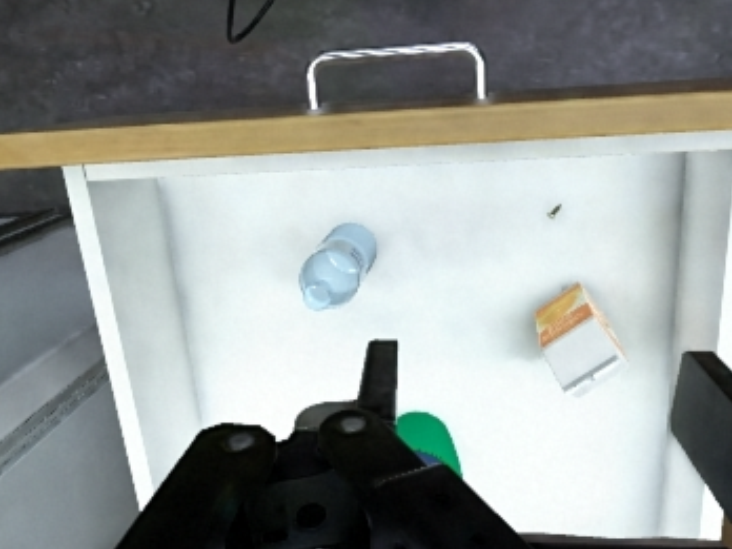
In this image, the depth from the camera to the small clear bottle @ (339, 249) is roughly 0.439 m.
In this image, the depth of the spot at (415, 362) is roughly 0.531 m.
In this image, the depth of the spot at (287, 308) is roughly 0.534 m.
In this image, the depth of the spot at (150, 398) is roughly 0.491 m.
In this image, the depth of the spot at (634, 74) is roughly 1.108 m.
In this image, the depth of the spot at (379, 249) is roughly 0.510 m.
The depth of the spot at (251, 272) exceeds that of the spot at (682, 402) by 0.373 m.
